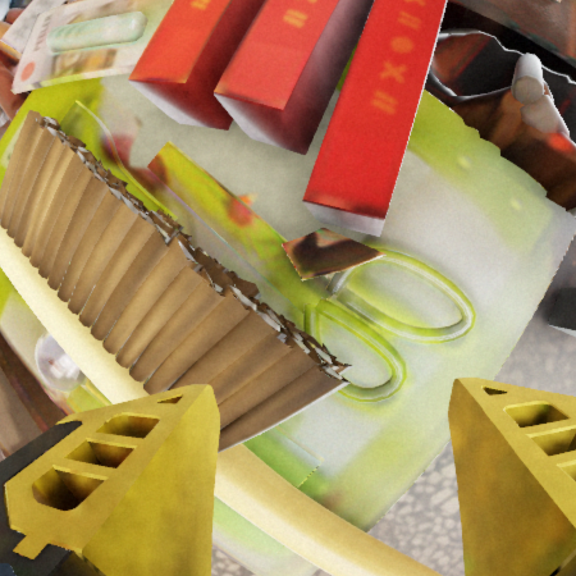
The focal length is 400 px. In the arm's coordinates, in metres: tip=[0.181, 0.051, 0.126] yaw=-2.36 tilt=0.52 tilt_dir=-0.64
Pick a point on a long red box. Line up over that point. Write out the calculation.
Long red box: pixel (352, 181)
Spot straight below the gripper: (348, 346)
Offset right in the picture ≈ 0.005 m
Offset up in the picture ≈ 0.061 m
Picture right, in the arm's axes = (cos(yaw), sin(yaw)) = (cos(-2.36), sin(-2.36)) = (-0.710, -0.704)
Picture up, in the arm's axes = (-sin(yaw), cos(yaw)) = (0.704, -0.710)
Move = offset right × picture right + offset up × picture up = 0.005 × (-0.710, -0.704) + 0.061 × (0.704, -0.710) = (0.039, -0.047) m
New position = tip + move = (0.181, 0.051) + (0.039, -0.047) = (0.220, 0.004) m
Distance to move = √(0.039² + (-0.047)²) = 0.061 m
Lined up before the move (within 0.02 m)? 0.061 ≥ 0.02, so no
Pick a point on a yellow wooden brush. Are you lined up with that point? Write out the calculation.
Yellow wooden brush: pixel (170, 309)
Spot straight below the gripper: (348, 346)
Offset right in the picture ≈ -0.068 m
Offset up in the picture ≈ 0.020 m
Picture right, in the arm's axes = (cos(yaw), sin(yaw)) = (cos(-2.36), sin(-2.36)) = (-0.710, -0.704)
Picture up, in the arm's axes = (-sin(yaw), cos(yaw)) = (0.704, -0.710)
Move = offset right × picture right + offset up × picture up = -0.068 × (-0.710, -0.704) + 0.020 × (0.704, -0.710) = (0.062, 0.034) m
New position = tip + move = (0.181, 0.051) + (0.062, 0.034) = (0.243, 0.085) m
Distance to move = √(0.062² + 0.034²) = 0.071 m
Lined up (within 0.02 m)? 0.071 ≥ 0.02, so no
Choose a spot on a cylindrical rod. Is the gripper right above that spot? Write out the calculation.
Cylindrical rod: pixel (528, 69)
Spot straight below the gripper: (348, 346)
Offset right in the picture ≈ 0.088 m
Offset up in the picture ≈ 0.121 m
Picture right, in the arm's axes = (cos(yaw), sin(yaw)) = (cos(-2.36), sin(-2.36)) = (-0.710, -0.704)
Picture up, in the arm's axes = (-sin(yaw), cos(yaw)) = (0.704, -0.710)
Move = offset right × picture right + offset up × picture up = 0.088 × (-0.710, -0.704) + 0.121 × (0.704, -0.710) = (0.023, -0.148) m
New position = tip + move = (0.181, 0.051) + (0.023, -0.148) = (0.204, -0.097) m
Distance to move = √(0.023² + (-0.148)²) = 0.150 m
Lined up (within 0.02 m)? 0.150 ≥ 0.02, so no
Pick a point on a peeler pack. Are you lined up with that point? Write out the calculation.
Peeler pack: pixel (97, 27)
Spot straight below the gripper: (348, 346)
Offset right in the picture ≈ -0.141 m
Offset up in the picture ≈ 0.181 m
Picture right, in the arm's axes = (cos(yaw), sin(yaw)) = (cos(-2.36), sin(-2.36)) = (-0.710, -0.704)
Picture up, in the arm's axes = (-sin(yaw), cos(yaw)) = (0.704, -0.710)
Move = offset right × picture right + offset up × picture up = -0.141 × (-0.710, -0.704) + 0.181 × (0.704, -0.710) = (0.228, -0.029) m
New position = tip + move = (0.181, 0.051) + (0.228, -0.029) = (0.409, 0.022) m
Distance to move = √(0.228² + (-0.029)²) = 0.230 m
Lined up (within 0.02 m)? 0.230 ≥ 0.02, so no
